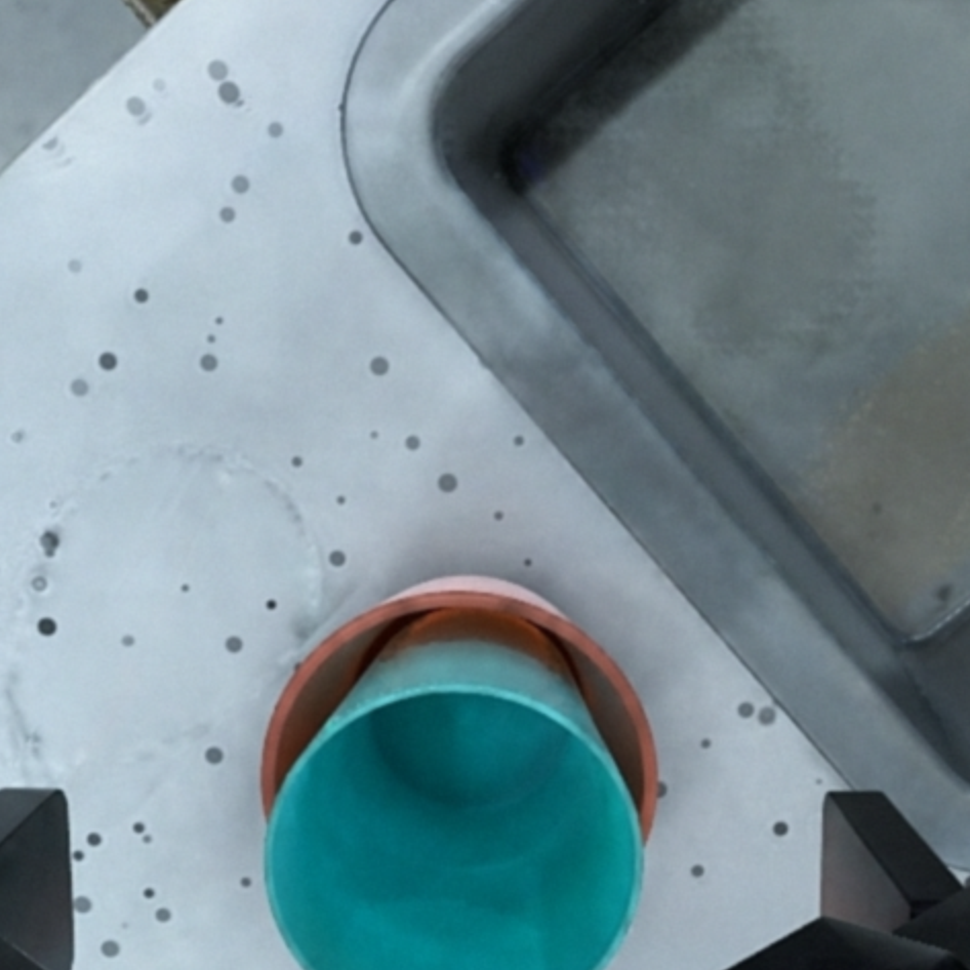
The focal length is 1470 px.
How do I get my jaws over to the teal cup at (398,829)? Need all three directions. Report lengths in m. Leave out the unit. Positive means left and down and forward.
[0.012, 0.019, 0.055]

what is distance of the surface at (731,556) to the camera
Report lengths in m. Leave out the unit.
0.249

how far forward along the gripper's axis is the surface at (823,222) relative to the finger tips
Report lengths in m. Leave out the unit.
0.137

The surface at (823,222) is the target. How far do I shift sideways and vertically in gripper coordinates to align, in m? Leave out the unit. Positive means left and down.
[-0.070, -0.082]

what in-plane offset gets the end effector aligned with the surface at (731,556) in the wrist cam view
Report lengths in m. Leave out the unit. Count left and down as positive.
[-0.044, -0.022]

